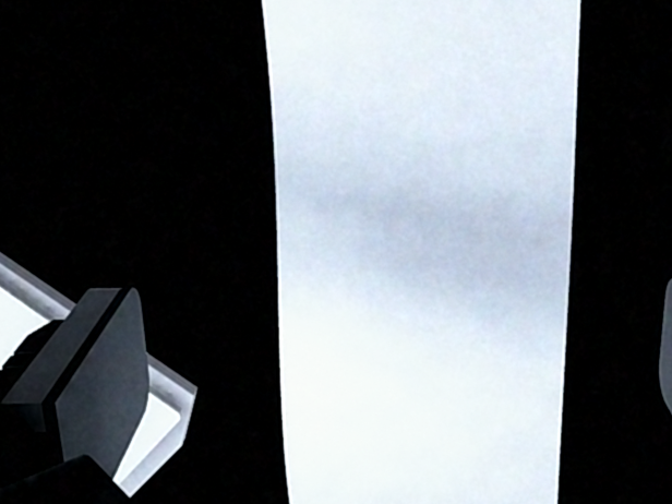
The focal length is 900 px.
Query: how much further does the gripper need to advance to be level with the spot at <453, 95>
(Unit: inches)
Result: 2.0in
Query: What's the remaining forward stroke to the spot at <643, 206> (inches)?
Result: 2.0in
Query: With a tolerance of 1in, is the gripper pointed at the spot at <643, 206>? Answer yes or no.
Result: no
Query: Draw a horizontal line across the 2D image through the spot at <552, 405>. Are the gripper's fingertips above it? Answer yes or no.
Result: yes
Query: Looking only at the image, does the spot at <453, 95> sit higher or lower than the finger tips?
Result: higher
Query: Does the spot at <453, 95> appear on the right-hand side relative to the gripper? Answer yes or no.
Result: yes
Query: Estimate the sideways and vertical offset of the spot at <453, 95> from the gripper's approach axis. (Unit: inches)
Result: right by 0.4in and up by 1.1in
